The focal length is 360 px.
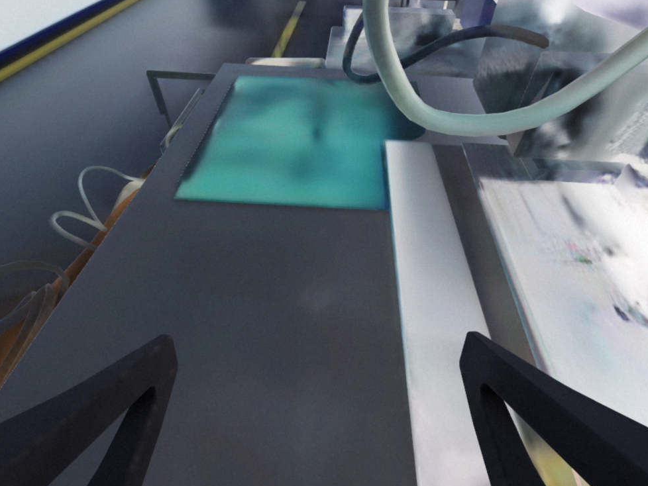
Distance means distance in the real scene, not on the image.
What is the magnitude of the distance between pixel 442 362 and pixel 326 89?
548 mm

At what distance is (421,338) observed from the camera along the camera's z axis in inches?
12.80

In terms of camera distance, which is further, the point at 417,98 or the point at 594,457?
the point at 417,98

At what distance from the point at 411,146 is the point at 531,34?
0.643 ft

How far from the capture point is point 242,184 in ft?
1.587

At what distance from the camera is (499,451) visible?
3.54 inches

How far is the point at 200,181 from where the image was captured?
48.7 centimetres

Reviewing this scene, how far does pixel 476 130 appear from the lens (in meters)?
0.148

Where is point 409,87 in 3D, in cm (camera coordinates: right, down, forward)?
(3.4, -6.2, 14.3)

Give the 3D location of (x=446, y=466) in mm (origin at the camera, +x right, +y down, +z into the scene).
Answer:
(87, 160, 257)

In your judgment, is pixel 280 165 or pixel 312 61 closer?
pixel 280 165

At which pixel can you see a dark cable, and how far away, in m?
(435,46), 0.464 m

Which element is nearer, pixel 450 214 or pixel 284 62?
pixel 450 214

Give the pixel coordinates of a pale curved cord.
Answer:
(134, 185)

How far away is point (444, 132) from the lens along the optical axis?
0.153 metres

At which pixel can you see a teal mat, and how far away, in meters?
(287, 146), 0.547 meters

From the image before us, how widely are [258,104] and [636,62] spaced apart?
0.585m

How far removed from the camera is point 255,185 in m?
0.482

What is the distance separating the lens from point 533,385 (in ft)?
0.249

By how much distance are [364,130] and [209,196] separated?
273 millimetres
